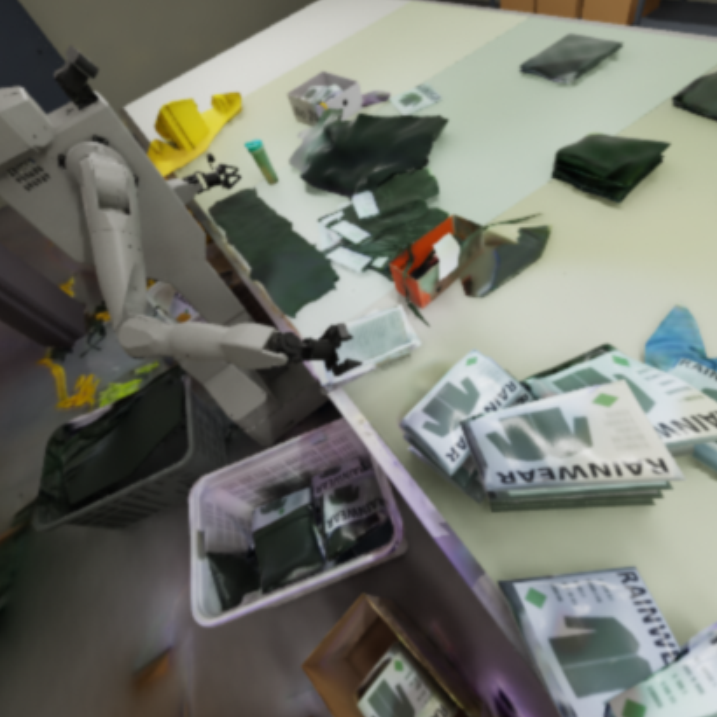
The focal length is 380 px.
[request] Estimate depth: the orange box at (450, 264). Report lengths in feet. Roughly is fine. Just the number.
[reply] 4
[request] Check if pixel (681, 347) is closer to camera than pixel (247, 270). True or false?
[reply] true
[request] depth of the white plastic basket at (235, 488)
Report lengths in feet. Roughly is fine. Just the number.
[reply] 6
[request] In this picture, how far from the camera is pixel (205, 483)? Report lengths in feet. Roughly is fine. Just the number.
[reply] 5
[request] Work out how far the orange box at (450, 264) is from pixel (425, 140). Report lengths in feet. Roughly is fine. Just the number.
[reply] 3
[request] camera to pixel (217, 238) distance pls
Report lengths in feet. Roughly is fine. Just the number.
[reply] 6
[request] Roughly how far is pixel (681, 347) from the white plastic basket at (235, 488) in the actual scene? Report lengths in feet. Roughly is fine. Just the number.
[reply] 6
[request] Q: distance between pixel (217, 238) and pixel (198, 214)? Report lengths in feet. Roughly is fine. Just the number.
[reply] 1
